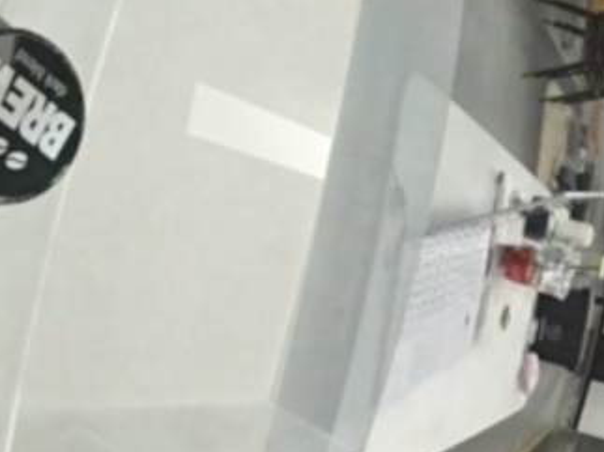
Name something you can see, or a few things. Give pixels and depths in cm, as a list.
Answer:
- red drink (511, 264): 110.6 cm

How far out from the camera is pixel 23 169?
112 mm

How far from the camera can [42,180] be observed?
0.116 metres

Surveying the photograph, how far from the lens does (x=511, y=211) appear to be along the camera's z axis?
2.344 ft

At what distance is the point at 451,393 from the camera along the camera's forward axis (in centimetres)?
110.6

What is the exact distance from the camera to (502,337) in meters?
1.327

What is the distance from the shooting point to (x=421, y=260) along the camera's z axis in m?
0.835
